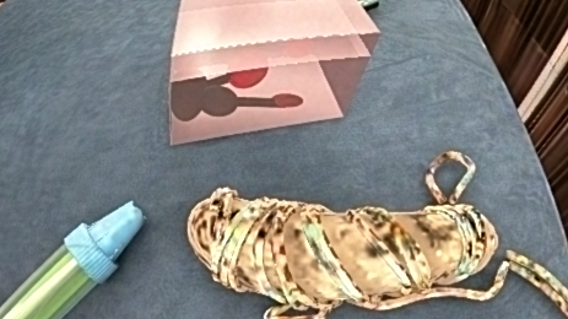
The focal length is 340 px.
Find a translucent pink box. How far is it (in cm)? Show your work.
Pixel: (326, 82)
Edge pixels: (169, 113), (358, 83)
Size in pixels = sqrt((358 - 169)^2 + (113 - 83)^2) = 191 px
Physical size ≈ 12.6 cm
Distance = focal length * physical size / size in pixels = 340 * 12.6 / 191 = 22.4 cm
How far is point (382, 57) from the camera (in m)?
0.30
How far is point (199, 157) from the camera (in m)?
0.21
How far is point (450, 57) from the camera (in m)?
0.32
